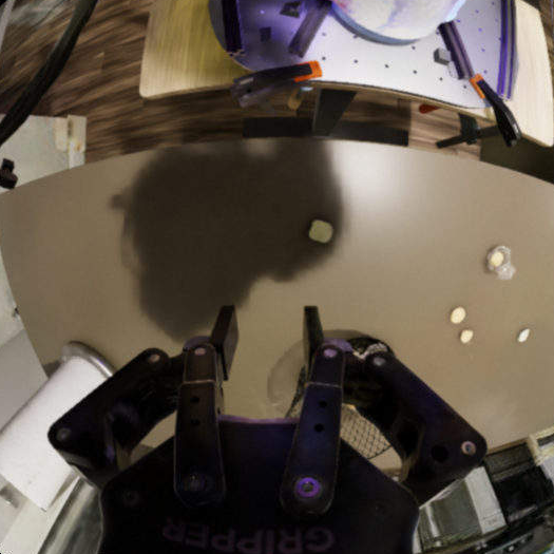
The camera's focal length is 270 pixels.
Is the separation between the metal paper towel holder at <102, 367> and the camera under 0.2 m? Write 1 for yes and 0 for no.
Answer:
0
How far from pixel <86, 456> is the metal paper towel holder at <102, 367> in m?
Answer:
0.464 m.
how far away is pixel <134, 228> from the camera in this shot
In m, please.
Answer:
0.330 m.
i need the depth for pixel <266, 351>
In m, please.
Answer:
0.380 m.
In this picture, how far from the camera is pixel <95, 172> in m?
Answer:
0.305 m.
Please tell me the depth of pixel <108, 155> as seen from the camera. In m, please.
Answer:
1.163 m.
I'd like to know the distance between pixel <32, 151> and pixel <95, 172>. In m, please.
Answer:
1.100 m.
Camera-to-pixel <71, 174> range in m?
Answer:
0.308 m.
